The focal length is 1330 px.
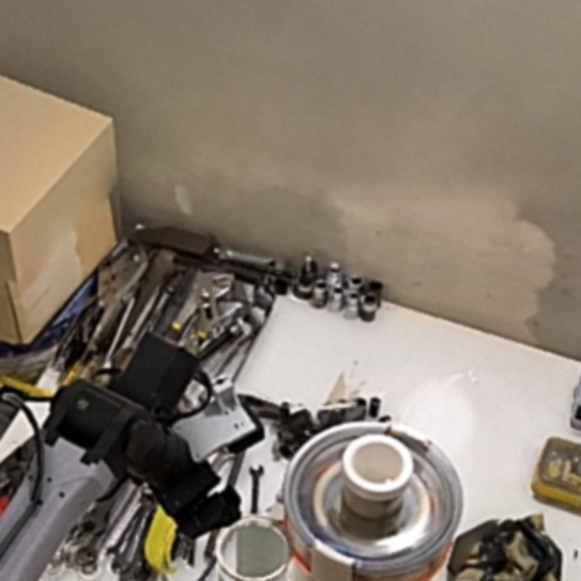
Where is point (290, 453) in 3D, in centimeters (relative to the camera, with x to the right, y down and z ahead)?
(0.0, 21.2, 171.8)

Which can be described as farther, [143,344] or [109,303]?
[109,303]

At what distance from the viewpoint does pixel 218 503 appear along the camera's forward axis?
4.303ft

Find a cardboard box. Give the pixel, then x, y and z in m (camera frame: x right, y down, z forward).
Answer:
(31, 233), at (-0.325, -0.071, 1.677)

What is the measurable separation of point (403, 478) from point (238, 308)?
575 mm

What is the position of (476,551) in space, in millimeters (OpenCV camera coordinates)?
(227, 318, 1596)

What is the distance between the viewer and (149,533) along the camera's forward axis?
5.286 feet

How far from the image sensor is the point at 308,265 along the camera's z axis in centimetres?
188.3

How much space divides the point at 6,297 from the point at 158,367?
21.79 inches

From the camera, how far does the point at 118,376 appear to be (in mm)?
1239

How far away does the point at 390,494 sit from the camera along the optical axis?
1367 mm

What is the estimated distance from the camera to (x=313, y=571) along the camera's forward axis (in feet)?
4.637

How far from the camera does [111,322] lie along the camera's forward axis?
181.4 centimetres

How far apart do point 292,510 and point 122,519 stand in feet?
1.052

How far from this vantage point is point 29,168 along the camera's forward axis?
170.0 centimetres

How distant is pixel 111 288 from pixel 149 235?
124 mm
